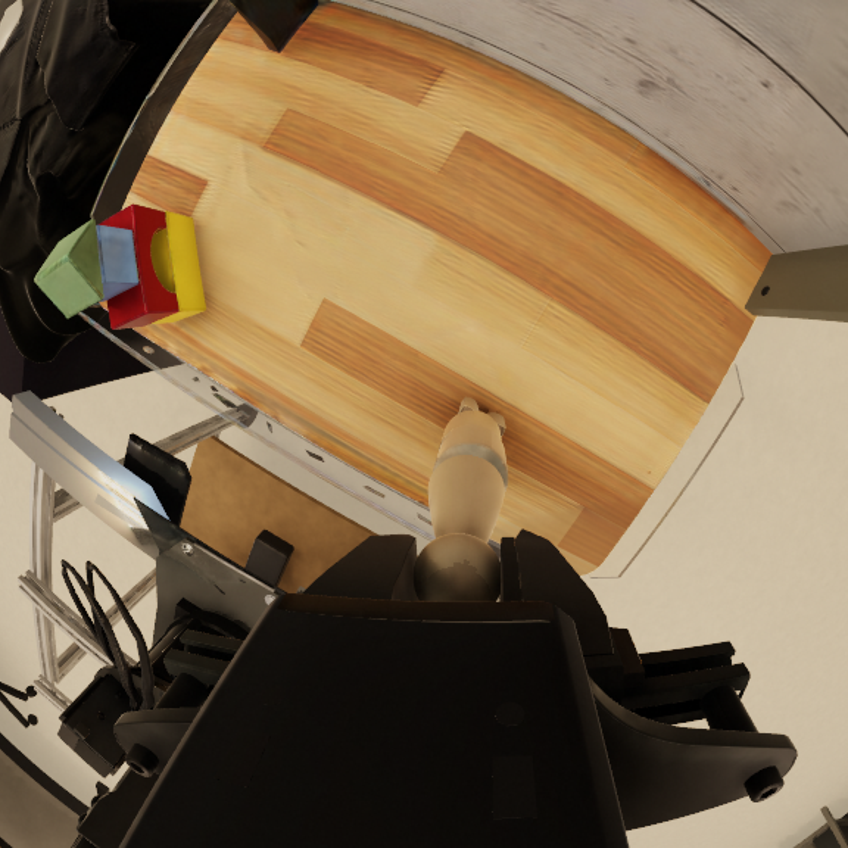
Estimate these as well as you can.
### Does the green triangular prism lie closer than 11 centimeters to the tips of the claw? Return a boolean.
false

### Up or down in the image to point at the red arch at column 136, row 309?
up

### How far is the blue cube displaced sideways from the gripper fingers? I need it in centimeters.
left: 16.9 centimeters

### Relative to the gripper, is the red arch on the left? Return a boolean.
true

### how far forward must the claw go to be level with the blue cube
I need it in centimeters.
~8.5 centimeters

### How far ahead, along the approach direction, is the red arch from the gripper fingers? I need it in centimeters.
~9.5 centimeters

